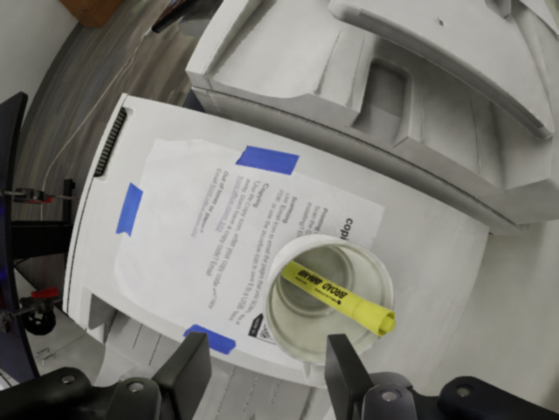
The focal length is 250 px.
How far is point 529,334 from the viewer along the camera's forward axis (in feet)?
0.762

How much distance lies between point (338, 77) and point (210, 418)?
0.490m

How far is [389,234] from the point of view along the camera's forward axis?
26.4cm

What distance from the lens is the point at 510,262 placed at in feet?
1.131

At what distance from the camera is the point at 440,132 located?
0.671 ft

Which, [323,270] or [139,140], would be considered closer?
[323,270]

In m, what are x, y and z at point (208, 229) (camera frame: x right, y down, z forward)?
(-0.078, 0.022, 0.264)

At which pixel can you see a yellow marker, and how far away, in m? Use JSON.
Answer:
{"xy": [339, 301], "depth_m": 0.165}

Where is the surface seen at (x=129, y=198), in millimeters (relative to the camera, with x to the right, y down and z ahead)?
(-183, -14, 266)

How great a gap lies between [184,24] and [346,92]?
1.047 ft

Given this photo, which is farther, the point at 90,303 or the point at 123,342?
the point at 123,342

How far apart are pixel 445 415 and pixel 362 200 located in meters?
0.243

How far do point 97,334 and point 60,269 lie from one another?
1.540 meters

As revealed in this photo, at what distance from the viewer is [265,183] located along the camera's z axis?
0.874 feet

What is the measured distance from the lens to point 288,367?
0.843 feet

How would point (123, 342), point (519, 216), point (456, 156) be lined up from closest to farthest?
point (456, 156)
point (519, 216)
point (123, 342)

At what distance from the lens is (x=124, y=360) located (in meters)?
0.305

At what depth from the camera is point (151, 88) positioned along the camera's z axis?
1290mm
